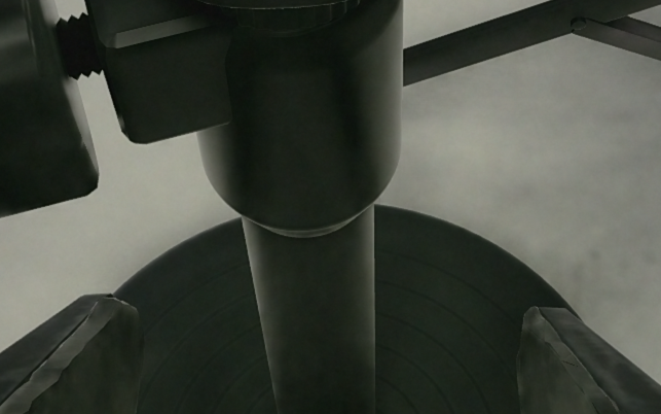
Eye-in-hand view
Q: Please report the distance between the lens and the spot at pixel (504,57). (Unit: cm)
A: 28.5
Q: Please report the distance between the lens and the spot at pixel (611,73). (Unit: cm)
A: 28.2
Q: Please report the distance between the lens and the spot at pixel (383,0). (Unit: cm)
A: 10.6
